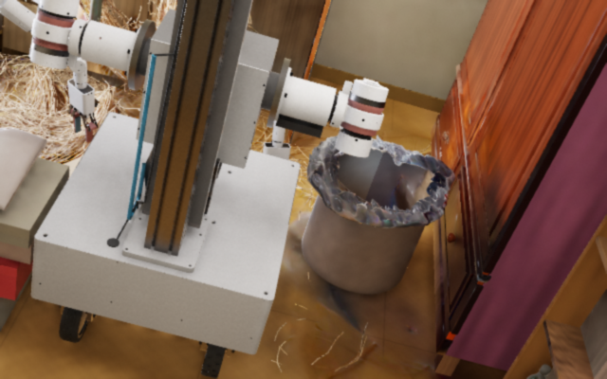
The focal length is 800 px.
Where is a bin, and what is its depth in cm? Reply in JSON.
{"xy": [354, 202], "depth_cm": 226.7}
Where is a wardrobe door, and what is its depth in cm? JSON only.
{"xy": [511, 158], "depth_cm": 206.0}
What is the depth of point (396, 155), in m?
2.559
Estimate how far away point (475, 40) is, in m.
2.811
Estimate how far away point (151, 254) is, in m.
1.818
